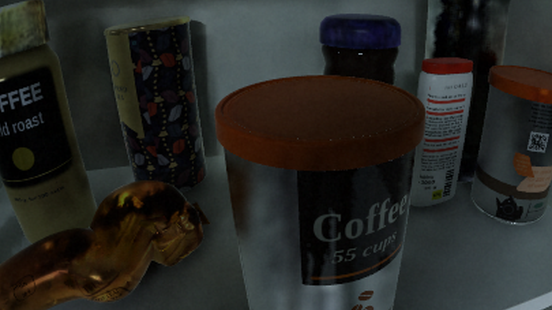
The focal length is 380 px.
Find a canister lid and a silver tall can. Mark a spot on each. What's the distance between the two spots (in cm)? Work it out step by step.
Canister lid: pixel (295, 118), depth ≈ 12.1 cm
Silver tall can: pixel (340, 234), depth ≈ 11.8 cm
Difference in the image plane ≈ 4.0 cm
Depth difference = 12.1 - 11.8 = 0.3 cm
Distance = √(difference in the image plane² + depth difference²) = √(4.0² + 0.3²) = 4.0 cm
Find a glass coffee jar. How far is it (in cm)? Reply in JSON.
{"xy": [27, 129], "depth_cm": 20.7}
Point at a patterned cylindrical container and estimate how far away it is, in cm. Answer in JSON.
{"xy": [168, 111], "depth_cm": 29.0}
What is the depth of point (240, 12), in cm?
33.3
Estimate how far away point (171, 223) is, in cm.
23.1
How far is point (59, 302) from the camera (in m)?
0.19
